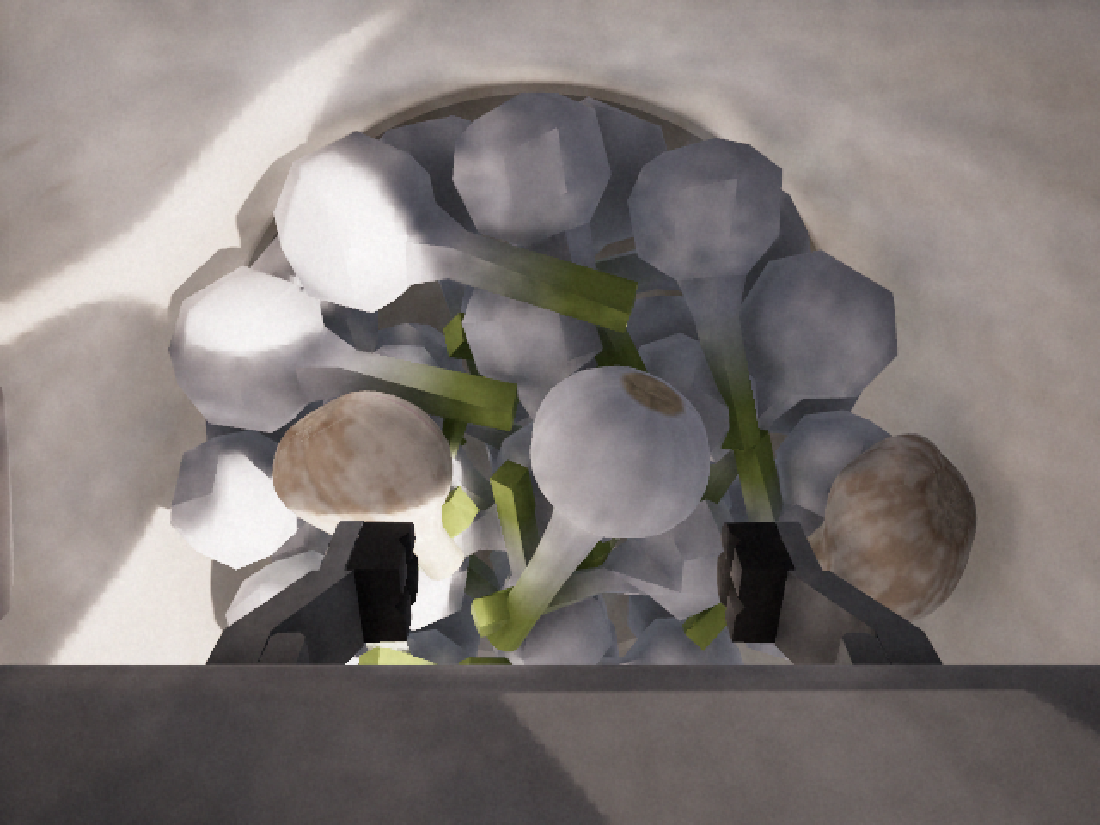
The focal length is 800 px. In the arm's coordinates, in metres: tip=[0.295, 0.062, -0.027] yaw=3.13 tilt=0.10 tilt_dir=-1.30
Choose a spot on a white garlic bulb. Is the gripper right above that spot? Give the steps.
White garlic bulb: at (593, 433)
Spot straight below the gripper: (568, 478)
Offset right in the image ≈ 0.006 m
Offset up in the image ≈ 0.011 m
Image right, in the arm's axes = (cos(yaw), sin(yaw)) = (cos(3.13), sin(3.13)) = (-1.000, 0.012)
Image up, in the arm's axes = (-sin(yaw), cos(yaw)) = (-0.012, -1.000)
Move = offset right × image right + offset up × image up = 0.006 × (-1.000, 0.012) + 0.011 × (-0.012, -1.000) = (-0.006, -0.011) m
Goal = tip + move = (0.295, 0.062) + (-0.006, -0.011) = (0.289, 0.051) m
Distance to move = √((-0.006)² + (-0.011)²) = 0.013 m
Lined up (within 0.02 m)? 0.013 < 0.02, so yes
